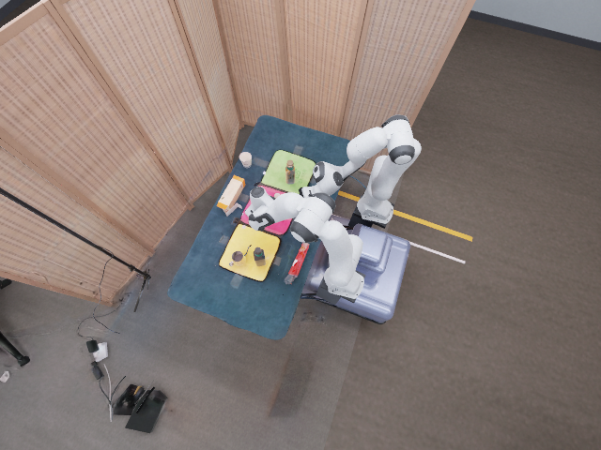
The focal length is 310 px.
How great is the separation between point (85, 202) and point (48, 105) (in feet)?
1.847

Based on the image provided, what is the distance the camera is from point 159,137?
1957 millimetres

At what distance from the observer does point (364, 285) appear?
2.111m

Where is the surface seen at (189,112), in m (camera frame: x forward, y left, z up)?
(2.028, 0.723, 0.735)

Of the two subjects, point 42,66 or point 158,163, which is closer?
point 42,66

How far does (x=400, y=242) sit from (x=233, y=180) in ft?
4.052

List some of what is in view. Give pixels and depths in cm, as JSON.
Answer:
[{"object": "yellow mat", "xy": [262, 238], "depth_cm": 185.3}, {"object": "long red plastic package", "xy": [292, 277], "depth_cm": 174.7}]

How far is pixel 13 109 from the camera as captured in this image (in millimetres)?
1211

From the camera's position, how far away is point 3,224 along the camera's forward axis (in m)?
1.388

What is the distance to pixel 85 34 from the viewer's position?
1.308m

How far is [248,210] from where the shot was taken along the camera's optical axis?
165.1 centimetres

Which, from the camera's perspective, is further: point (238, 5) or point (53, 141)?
point (238, 5)

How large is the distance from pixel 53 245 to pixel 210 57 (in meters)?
1.482

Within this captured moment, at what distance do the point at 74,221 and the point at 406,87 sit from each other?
2113 mm

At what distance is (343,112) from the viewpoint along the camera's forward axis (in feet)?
7.570

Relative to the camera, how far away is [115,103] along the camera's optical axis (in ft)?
5.201

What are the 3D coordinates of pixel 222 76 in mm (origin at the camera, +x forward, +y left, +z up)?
(2353, 591, 1122)

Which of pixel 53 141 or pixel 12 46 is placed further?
pixel 53 141
